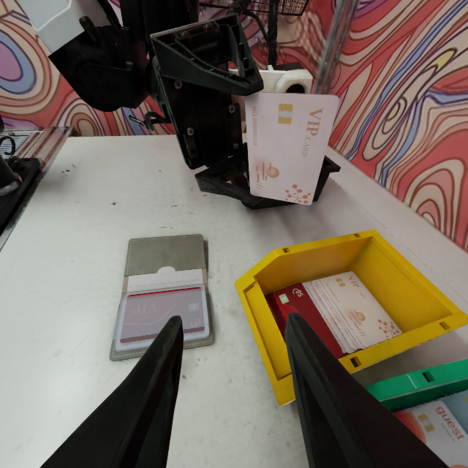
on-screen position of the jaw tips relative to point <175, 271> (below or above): Below
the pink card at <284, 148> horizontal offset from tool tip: Right: 3.8cm
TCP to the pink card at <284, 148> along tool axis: 9.6cm
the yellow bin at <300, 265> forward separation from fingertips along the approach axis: 12.9cm
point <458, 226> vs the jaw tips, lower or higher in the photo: Higher
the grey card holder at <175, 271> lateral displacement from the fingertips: Left: 7.3cm
